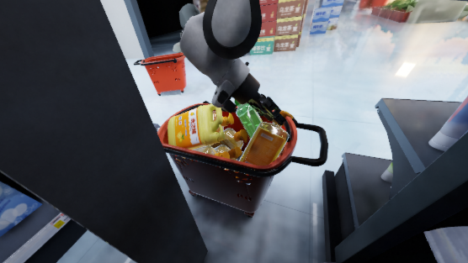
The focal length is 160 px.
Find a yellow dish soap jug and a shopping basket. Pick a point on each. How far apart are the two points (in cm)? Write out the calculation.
Yellow dish soap jug: at (183, 128), depth ≈ 57.5 cm
Shopping basket: at (165, 80), depth ≈ 177.5 cm
Offset across the image ≈ 80.2 cm
Depth offset = 177.5 - 57.5 = 120.0 cm
Distance = √(offset across the image² + depth offset²) = √(80.2² + 120.0²) = 144.3 cm
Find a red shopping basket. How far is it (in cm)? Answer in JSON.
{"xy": [215, 188], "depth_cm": 62.7}
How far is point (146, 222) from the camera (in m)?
0.266
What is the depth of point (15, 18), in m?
0.108
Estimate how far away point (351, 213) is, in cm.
51.3
